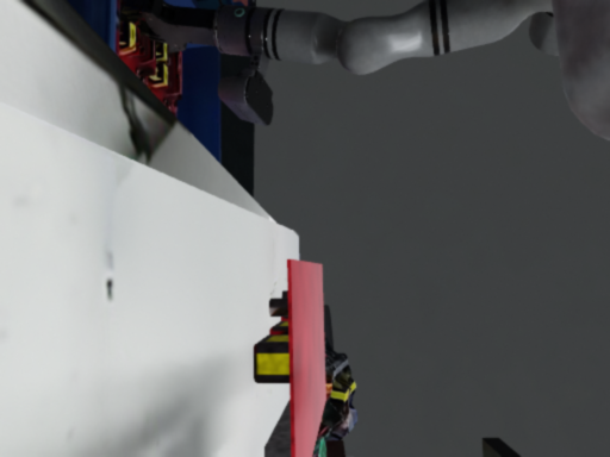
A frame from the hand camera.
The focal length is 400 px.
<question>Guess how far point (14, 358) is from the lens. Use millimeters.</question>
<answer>78</answer>
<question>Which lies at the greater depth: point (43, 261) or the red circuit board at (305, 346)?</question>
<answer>red circuit board at (305, 346)</answer>
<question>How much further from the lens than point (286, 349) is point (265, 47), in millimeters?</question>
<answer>240</answer>
